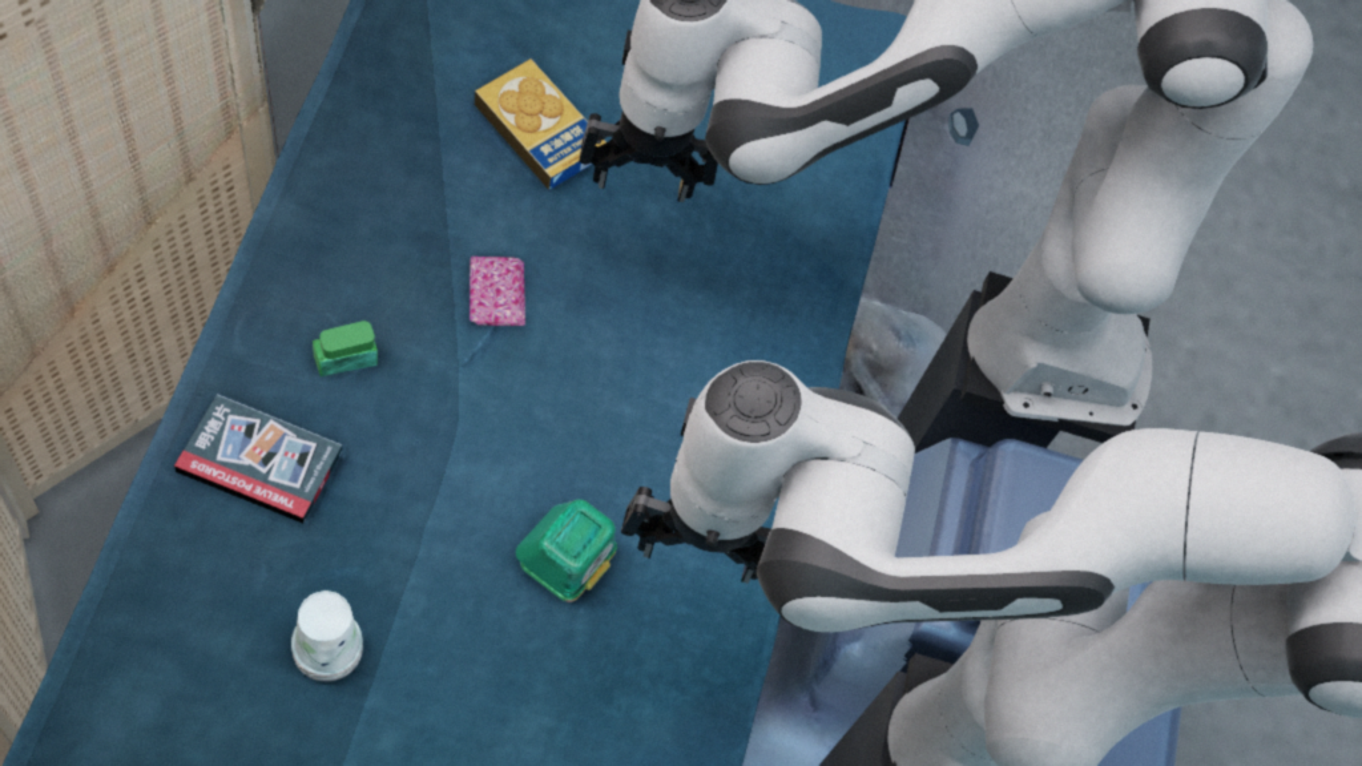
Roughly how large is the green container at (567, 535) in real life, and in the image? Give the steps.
Physical size ≈ 10.4 cm
Opposite edges: (540, 583), (601, 512)
Apparent size = √((601 - 540)² + (583 - 512)²) = 94 px
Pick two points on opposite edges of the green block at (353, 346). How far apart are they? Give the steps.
Physical size ≈ 6.8 cm
Opposite edges: (314, 354), (375, 342)
Apparent size = √((375 - 314)² + (354 - 342)²) = 62 px
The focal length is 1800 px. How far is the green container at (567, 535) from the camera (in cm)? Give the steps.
Depth = focal length · physical size / apparent size = 1800 · 10.4 / 94 = 199.1 cm
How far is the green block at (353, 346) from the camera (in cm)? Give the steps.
Depth = focal length · physical size / apparent size = 1800 · 6.8 / 62 = 197.4 cm
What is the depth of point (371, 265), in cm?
207.1
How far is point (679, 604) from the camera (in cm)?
194.3
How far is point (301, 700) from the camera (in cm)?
183.6
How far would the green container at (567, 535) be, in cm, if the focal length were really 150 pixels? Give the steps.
Depth = focal length · physical size / apparent size = 150 · 10.4 / 94 = 16.6 cm
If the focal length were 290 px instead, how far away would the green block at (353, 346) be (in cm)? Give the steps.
Depth = focal length · physical size / apparent size = 290 · 6.8 / 62 = 31.8 cm
